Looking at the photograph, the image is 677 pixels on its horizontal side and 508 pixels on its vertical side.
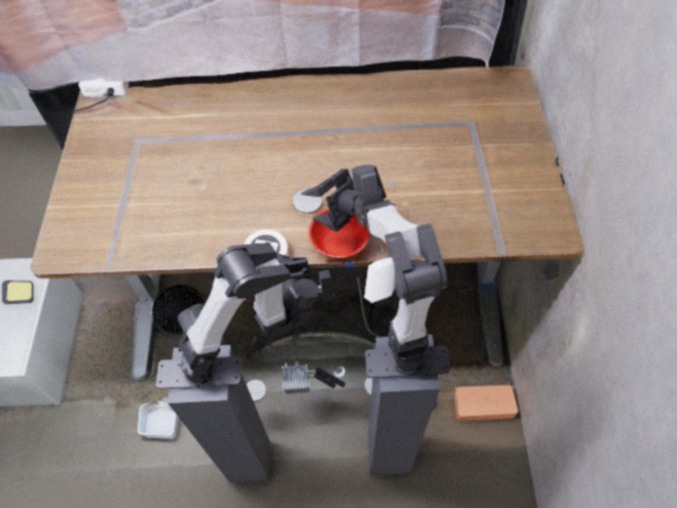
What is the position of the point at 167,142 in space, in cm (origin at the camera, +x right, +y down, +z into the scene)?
(-52.2, -34.1, 186.9)

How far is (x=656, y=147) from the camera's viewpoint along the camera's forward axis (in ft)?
4.125

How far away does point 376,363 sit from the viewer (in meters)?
1.466

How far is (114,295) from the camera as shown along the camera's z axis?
2579 mm

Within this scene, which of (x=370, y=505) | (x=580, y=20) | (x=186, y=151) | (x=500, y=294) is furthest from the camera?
(x=500, y=294)

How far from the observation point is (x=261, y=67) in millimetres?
1933

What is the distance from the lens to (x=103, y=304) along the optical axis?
2559 mm

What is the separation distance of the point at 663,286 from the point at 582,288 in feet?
1.378

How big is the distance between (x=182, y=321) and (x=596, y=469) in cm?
148.7

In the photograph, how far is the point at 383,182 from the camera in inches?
69.74

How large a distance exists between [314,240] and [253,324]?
97.6cm

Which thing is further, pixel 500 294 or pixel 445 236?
pixel 500 294

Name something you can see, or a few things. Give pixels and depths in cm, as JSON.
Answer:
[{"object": "white tub", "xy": [162, 416], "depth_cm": 229.6}, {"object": "orange rectangular block", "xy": [477, 406], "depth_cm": 223.7}, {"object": "yellow rounded rectangle", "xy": [19, 292], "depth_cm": 222.5}]

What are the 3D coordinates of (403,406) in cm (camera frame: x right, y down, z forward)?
(16.4, 38.5, 154.1)

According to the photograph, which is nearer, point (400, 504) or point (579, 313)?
point (579, 313)

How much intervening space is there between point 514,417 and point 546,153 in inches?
39.90

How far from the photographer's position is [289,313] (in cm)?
143.6

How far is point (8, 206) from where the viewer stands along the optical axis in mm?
2840
